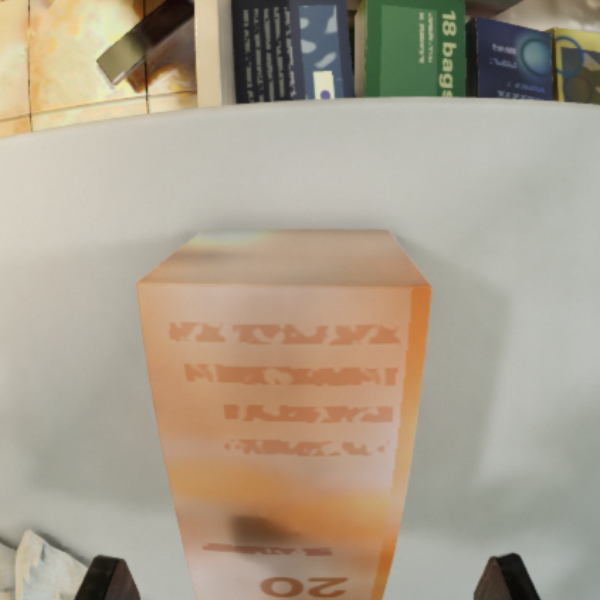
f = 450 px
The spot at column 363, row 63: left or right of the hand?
It's right for the spot at column 363, row 63.
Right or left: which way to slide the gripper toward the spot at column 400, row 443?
Right for the spot at column 400, row 443.
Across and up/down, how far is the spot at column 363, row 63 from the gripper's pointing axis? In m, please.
Shift 0.041 m to the right and 0.151 m up.
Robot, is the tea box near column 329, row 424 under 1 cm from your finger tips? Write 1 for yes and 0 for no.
0
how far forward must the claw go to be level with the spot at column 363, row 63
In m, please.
Approx. 0.223 m.
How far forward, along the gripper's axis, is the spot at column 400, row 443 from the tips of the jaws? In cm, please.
Estimated 1.8 cm.
